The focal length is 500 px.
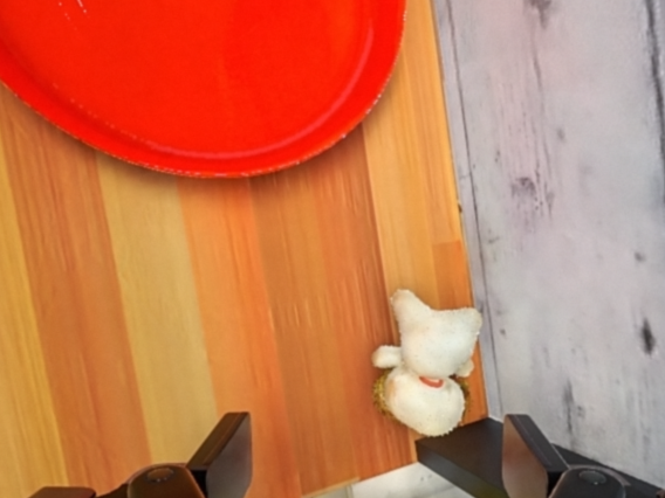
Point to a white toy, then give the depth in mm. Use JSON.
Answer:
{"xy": [423, 362], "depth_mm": 219}

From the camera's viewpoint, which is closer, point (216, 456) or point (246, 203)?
point (216, 456)

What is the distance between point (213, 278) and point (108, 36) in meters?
0.106

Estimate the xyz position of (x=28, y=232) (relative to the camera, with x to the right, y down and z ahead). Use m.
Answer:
(-0.116, -0.005, 0.207)

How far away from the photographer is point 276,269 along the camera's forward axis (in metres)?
0.235

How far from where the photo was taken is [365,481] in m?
0.242

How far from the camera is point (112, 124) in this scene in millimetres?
215

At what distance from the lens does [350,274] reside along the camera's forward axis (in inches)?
9.69

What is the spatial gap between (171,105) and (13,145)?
0.198 ft

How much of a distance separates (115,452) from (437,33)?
25.4 cm

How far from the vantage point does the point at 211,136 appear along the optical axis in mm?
227

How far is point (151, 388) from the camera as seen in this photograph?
0.707 ft

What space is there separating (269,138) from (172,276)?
75 mm

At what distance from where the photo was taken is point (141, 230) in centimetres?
21.9

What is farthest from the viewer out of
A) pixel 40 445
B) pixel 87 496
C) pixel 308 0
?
pixel 308 0

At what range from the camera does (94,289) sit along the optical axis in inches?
8.34

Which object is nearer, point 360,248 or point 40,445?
point 40,445

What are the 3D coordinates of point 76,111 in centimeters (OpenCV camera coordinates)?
(-9.9, -5.3, 21.0)
